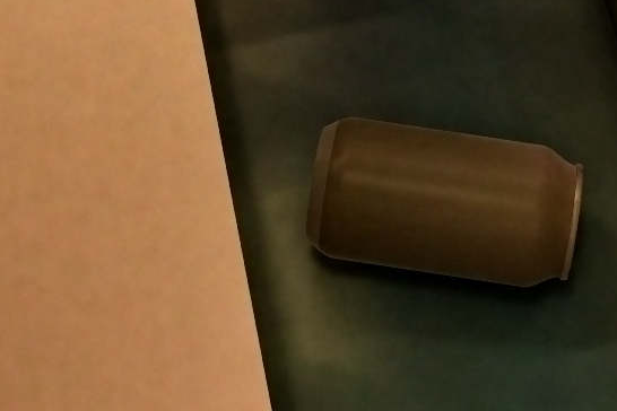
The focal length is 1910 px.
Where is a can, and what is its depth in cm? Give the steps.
Pixel: (515, 213)
Endpoints: (310, 182), (577, 223)
Apparent size = sqrt((577 - 310)^2 + (223 - 182)^2) = 270 px
True size ≈ 12.2 cm
Depth = focal length * true size / apparent size = 1910 * 12.2 / 270 = 86.3 cm
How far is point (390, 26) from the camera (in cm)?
96.5
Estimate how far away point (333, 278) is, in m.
0.90
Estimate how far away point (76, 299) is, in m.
0.67
